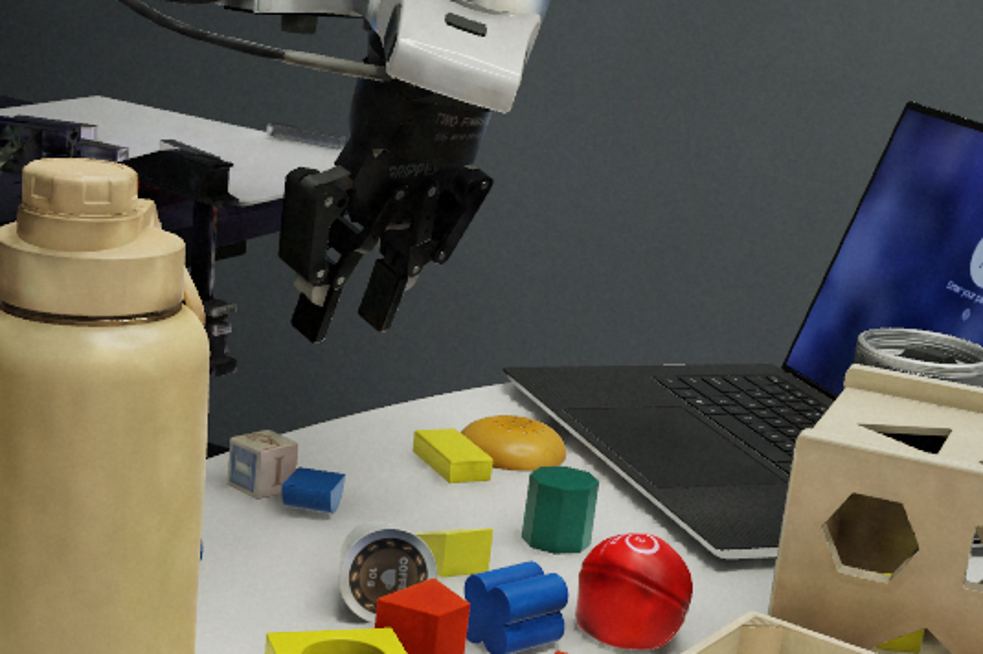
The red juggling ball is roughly 58 millimeters across.
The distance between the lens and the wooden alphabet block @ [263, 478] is 1078 millimeters.
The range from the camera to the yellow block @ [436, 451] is 1150 millimeters.
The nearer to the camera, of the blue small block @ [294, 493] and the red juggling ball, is the red juggling ball.
